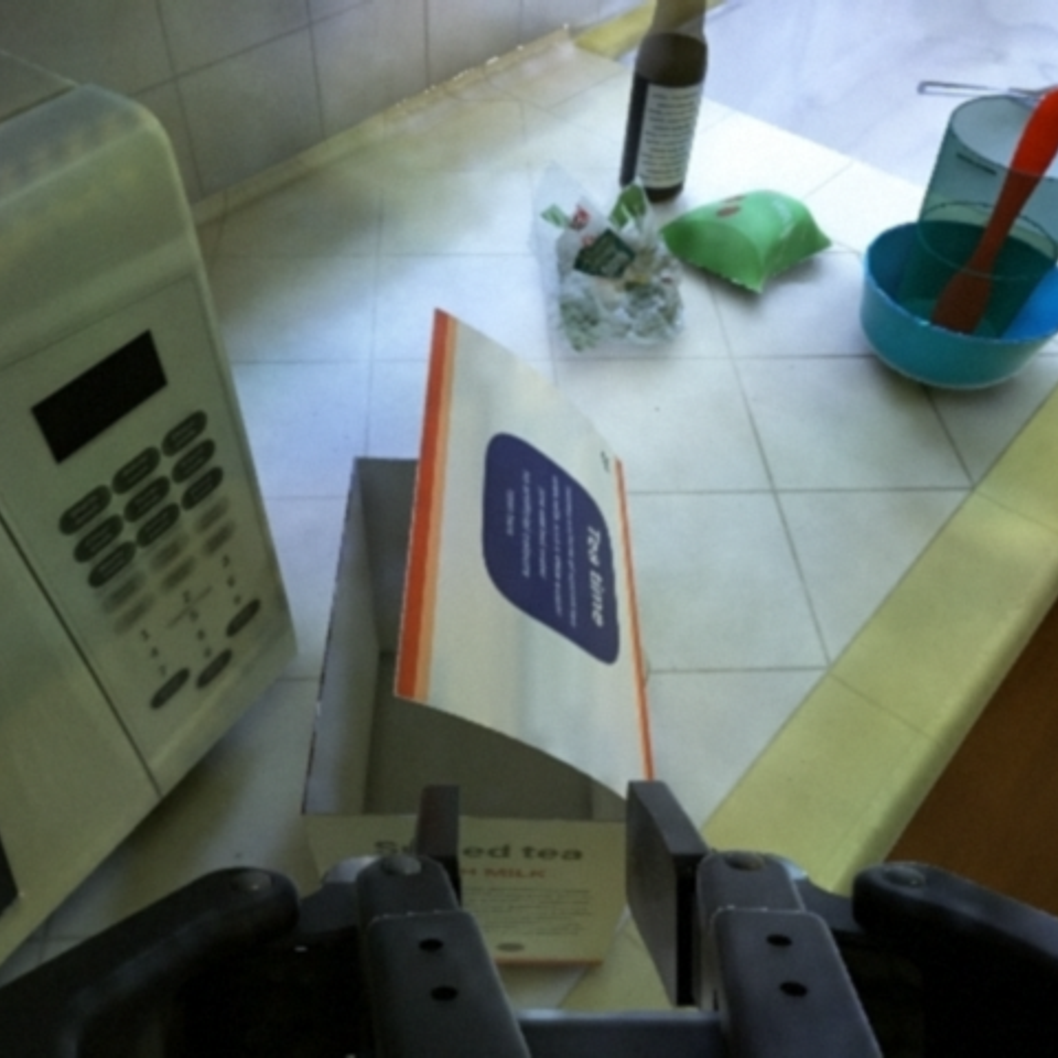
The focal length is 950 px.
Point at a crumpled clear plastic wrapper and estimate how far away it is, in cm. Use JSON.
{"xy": [613, 243], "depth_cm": 56.1}
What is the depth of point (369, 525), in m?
0.360
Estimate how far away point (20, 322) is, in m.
0.213
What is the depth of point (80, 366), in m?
0.232
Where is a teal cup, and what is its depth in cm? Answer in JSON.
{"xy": [959, 221], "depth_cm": 50.0}
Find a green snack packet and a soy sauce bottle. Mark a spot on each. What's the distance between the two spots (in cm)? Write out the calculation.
Green snack packet: pixel (783, 232), depth ≈ 61.8 cm
Soy sauce bottle: pixel (675, 62), depth ≈ 59.8 cm
Offset in the image plane ≈ 12.5 cm
Depth offset = 61.8 - 59.8 = 2.0 cm
Straight-line distance = √(offset in the image plane² + depth offset²) = √(12.5² + 2.0²) = 12.7 cm
